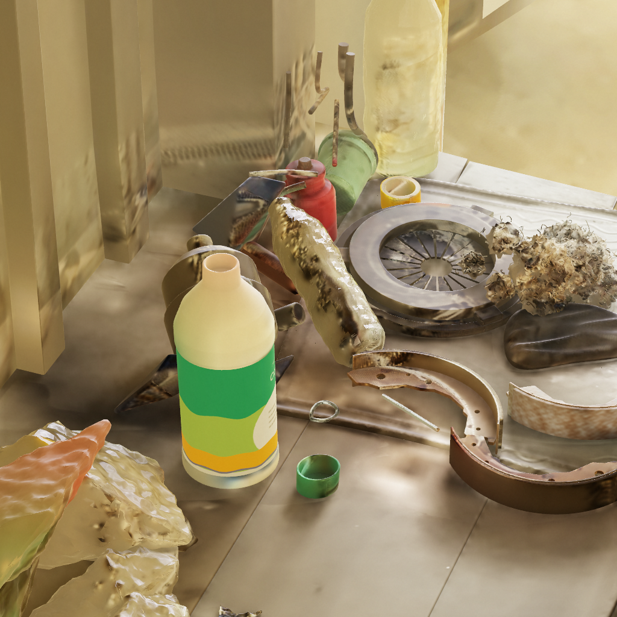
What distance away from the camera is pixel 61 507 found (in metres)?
2.01

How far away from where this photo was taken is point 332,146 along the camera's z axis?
2602mm

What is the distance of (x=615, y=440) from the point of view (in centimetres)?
234.3

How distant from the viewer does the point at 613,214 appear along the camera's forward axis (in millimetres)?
2677

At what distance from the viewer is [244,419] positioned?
2228 mm

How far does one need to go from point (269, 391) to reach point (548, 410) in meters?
0.30

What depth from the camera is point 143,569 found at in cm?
210.3

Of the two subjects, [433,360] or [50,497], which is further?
[433,360]

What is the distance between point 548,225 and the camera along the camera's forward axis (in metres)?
2.66

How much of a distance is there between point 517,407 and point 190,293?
0.38 m

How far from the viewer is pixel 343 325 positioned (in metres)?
2.41

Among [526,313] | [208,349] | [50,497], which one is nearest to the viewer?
[50,497]

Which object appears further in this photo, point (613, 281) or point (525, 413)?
point (613, 281)

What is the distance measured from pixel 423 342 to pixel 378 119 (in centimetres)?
34.6

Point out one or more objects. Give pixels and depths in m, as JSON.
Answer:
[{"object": "pinkish-orange packaging", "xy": [29, 524], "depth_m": 1.967}, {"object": "white green bottle", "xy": [237, 384], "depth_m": 2.200}, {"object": "mottled tan brake shoe", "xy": [569, 418], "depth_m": 2.329}, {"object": "crumpled plastic bottle", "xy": [293, 228], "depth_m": 2.480}, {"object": "curved brake shoe", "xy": [371, 363], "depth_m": 2.404}]

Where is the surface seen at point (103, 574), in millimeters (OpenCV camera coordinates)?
(-188, 243, 2094)

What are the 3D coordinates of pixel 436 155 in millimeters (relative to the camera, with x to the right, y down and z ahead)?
(153, -183, 2735)

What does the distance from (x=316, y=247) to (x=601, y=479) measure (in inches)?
16.89
